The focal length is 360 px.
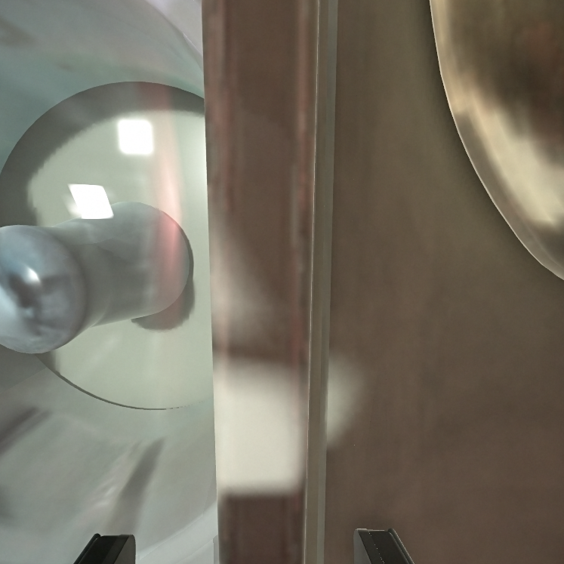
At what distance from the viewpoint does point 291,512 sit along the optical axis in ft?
0.195

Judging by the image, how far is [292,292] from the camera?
52 mm

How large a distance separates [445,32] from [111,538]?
0.091 meters

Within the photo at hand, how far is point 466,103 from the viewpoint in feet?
0.158

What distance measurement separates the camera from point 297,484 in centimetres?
5.9

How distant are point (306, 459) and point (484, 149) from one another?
5.4 cm

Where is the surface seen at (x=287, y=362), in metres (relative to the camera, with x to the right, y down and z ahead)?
(0.000, 0.012, 0.054)

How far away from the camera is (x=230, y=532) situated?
2.34 inches

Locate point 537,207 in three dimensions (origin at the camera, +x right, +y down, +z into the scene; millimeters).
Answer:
(32, -9, 47)

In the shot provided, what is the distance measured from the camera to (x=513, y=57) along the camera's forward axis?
3.9cm

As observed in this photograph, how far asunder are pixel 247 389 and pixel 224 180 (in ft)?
0.103

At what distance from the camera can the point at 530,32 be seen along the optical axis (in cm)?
3.6

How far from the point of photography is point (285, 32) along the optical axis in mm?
46

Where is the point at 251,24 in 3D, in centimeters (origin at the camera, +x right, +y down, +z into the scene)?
(-0.4, -3.3, 4.5)

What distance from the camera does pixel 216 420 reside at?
57 millimetres

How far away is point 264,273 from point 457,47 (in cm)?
3.7

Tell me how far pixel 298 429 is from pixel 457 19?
0.059 meters

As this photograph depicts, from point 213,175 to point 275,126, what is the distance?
1.1 cm
